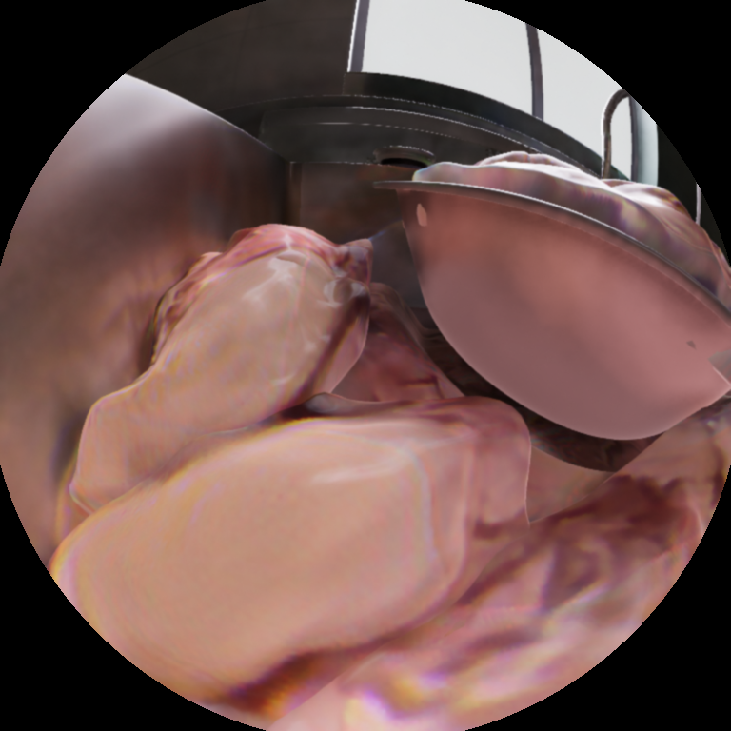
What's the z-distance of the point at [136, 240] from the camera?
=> 6.8 centimetres
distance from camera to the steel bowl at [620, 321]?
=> 5.6 centimetres
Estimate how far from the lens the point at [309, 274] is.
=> 9.6 centimetres
